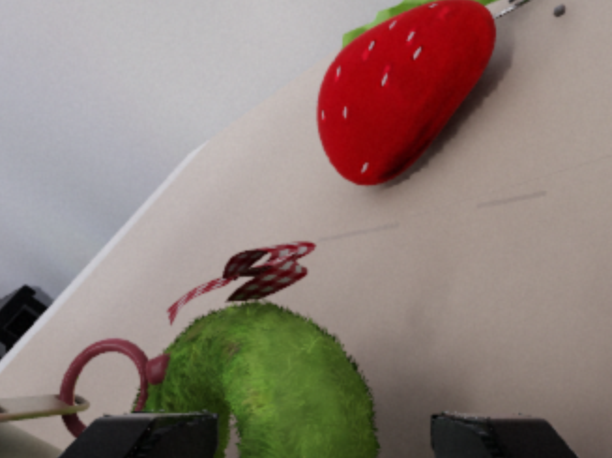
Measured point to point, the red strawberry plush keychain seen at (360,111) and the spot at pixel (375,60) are 0.9 inches apart.
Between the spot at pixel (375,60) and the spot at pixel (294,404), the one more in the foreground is the spot at pixel (294,404).
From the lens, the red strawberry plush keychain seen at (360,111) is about 8.0 inches away.
